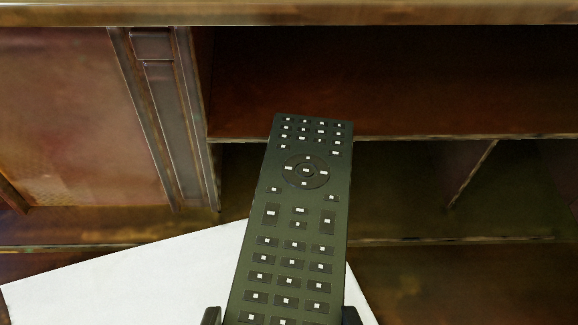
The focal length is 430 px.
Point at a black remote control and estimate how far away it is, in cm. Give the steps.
Pixel: (293, 252)
Opposite edges: (242, 244), (346, 257)
Span in the image = √((346 − 242)² + (257 − 244)²) = 105 px
True span ≈ 5.0 cm
Distance from the camera = focal length × true span / span in the image = 430 × 5.0 / 105 = 20.5 cm
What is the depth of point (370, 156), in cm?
46.4
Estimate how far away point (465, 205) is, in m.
0.431
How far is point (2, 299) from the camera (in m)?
0.383
